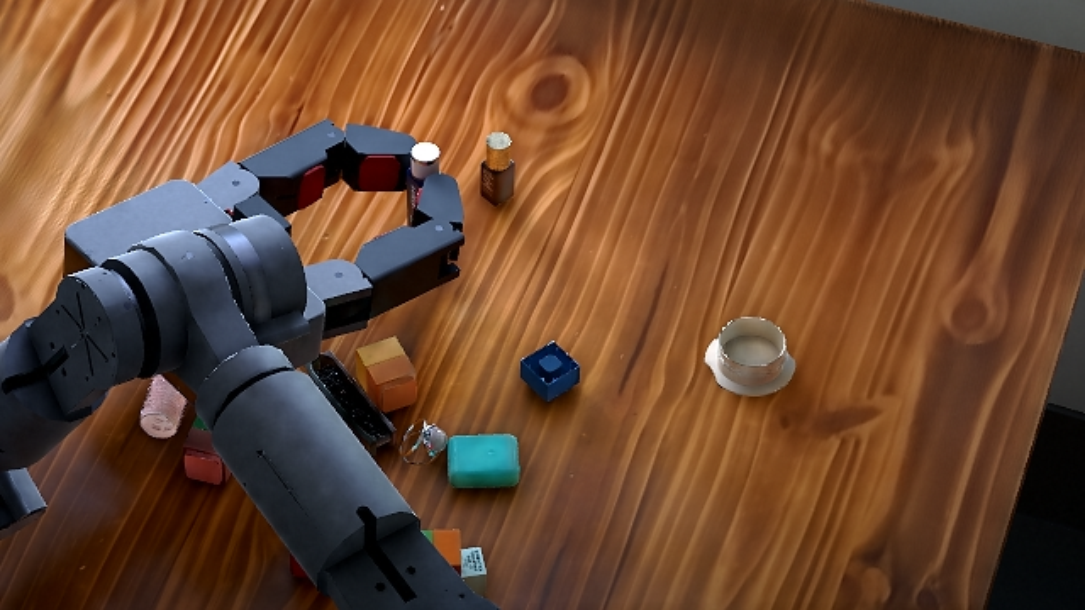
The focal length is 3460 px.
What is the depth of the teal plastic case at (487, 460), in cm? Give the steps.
True span ≈ 5.1 cm
Endpoints: (447, 462), (518, 460)
Apparent span = √((518 - 447)² + (462 - 460)²) = 71 px
Distance from the camera = focal length × true span / apparent span = 3460 × 5.1 / 71 = 248.5 cm
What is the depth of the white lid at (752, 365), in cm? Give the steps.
True span ≈ 6.3 cm
Endpoints: (731, 322), (767, 394)
Apparent span = √((767 - 731)² + (394 - 322)²) = 80 px
Distance from the camera = focal length × true span / apparent span = 3460 × 6.3 / 80 = 272.5 cm
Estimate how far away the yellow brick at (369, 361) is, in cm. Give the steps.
True span ≈ 4.1 cm
Endpoints: (356, 374), (395, 337)
Apparent span = √((395 - 356)² + (374 - 337)²) = 54 px
Distance from the camera = focal length × true span / apparent span = 3460 × 4.1 / 54 = 262.7 cm
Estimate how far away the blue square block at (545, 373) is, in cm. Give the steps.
True span ≈ 3.8 cm
Endpoints: (528, 384), (572, 358)
Apparent span = √((572 - 528)² + (384 - 358)²) = 51 px
Distance from the camera = focal length × true span / apparent span = 3460 × 3.8 / 51 = 257.8 cm
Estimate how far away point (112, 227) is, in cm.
249.4
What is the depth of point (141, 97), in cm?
276.8
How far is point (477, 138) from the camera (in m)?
2.745
